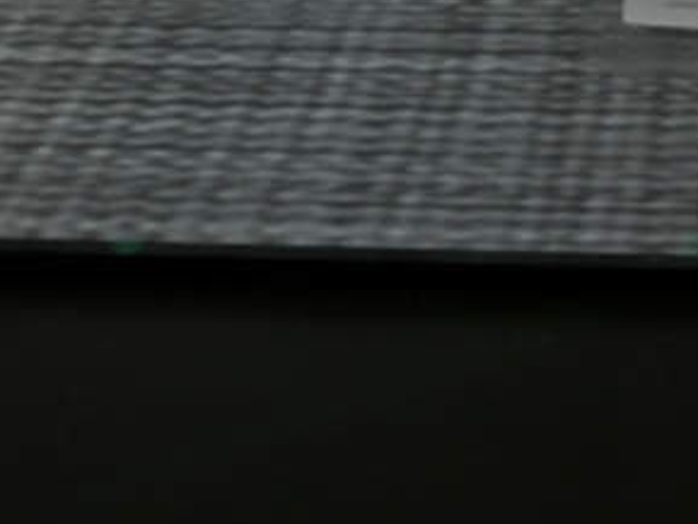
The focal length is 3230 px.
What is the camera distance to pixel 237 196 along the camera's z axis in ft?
0.742

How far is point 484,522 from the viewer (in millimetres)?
190

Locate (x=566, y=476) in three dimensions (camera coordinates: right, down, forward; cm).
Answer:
(1.3, 1.3, 19.5)

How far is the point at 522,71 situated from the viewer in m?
0.245

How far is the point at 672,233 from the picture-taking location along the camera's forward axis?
8.61 inches

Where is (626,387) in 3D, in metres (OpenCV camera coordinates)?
(0.018, 0.008, 0.205)

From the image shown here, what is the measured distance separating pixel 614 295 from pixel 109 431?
37 mm

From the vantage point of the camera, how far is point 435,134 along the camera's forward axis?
0.235 m

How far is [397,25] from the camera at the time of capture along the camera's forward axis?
25.5 cm

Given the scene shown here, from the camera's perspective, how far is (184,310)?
216 mm

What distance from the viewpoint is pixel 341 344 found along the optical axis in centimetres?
21.1

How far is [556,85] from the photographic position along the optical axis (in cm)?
24.3

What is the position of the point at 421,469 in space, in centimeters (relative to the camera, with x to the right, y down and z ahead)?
(0.4, 1.3, 19.6)
